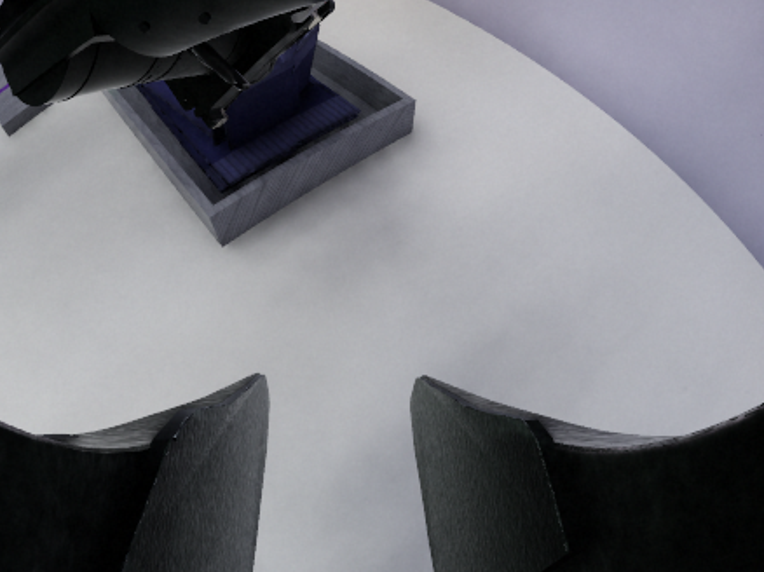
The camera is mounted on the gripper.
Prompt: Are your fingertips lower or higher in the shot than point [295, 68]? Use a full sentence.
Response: The fingertips are lower in the shot.

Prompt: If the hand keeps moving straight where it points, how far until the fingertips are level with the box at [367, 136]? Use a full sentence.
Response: The approach depth from the fingertips to the box at [367, 136] is about 29 cm.

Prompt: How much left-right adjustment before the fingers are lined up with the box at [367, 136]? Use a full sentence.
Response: The lateral move that lines the hand up with the box at [367, 136] is 3 cm to the right.

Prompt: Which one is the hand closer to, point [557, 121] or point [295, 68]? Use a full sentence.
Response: Looking at point [557, 121] and point [295, 68], the one closer to the robot's fingers is point [295, 68].

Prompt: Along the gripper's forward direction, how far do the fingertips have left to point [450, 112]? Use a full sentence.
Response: Along the tool axis, point [450, 112] sits beyond the tool tip by 36 cm.

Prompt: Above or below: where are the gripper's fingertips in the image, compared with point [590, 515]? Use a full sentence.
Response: In the image, the gripper's fingertips are above point [590, 515].

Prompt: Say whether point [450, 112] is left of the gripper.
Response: No.

